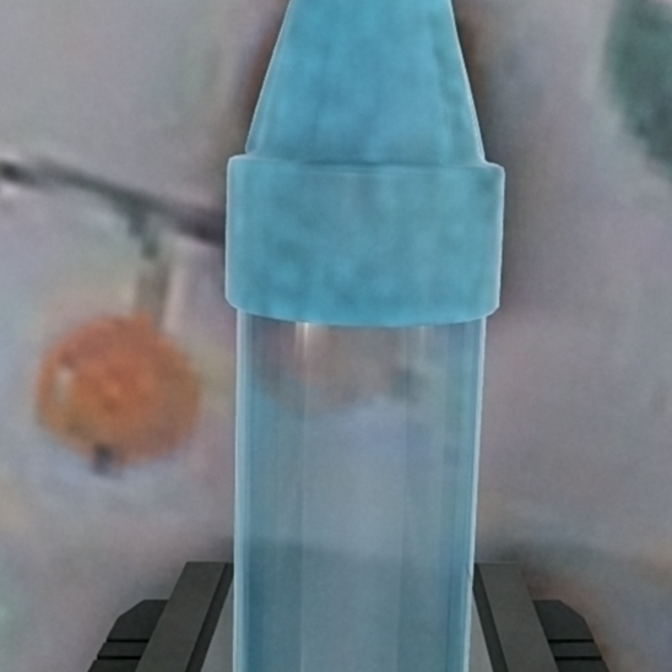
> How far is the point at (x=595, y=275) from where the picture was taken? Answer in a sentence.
The distance between the lens and the point at (x=595, y=275) is 13.8 centimetres.
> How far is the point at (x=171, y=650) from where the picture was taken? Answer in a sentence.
The distance between the lens and the point at (x=171, y=650) is 11.2 centimetres.
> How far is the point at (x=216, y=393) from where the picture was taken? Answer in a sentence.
The distance between the lens and the point at (x=216, y=393) is 14.2 centimetres.
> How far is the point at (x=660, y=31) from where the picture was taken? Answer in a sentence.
The distance between the lens and the point at (x=660, y=31) is 13.2 centimetres.
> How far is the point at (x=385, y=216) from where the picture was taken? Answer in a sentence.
The distance between the lens and the point at (x=385, y=216) is 10.5 centimetres.
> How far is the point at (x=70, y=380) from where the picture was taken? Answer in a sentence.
The distance between the lens and the point at (x=70, y=380) is 14.3 centimetres.
